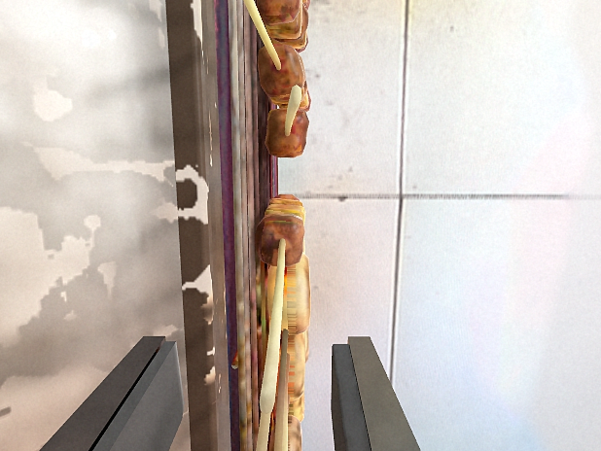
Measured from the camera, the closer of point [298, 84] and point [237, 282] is point [237, 282].
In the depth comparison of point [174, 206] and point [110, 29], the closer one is point [110, 29].
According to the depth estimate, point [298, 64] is 7.7 inches from the camera.
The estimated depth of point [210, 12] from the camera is 5.9 inches.
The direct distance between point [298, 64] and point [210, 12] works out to 2.1 inches.
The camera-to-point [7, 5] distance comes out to 3.9 inches.
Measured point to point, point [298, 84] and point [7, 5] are 4.7 inches apart.
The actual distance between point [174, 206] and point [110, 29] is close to 2.2 inches.
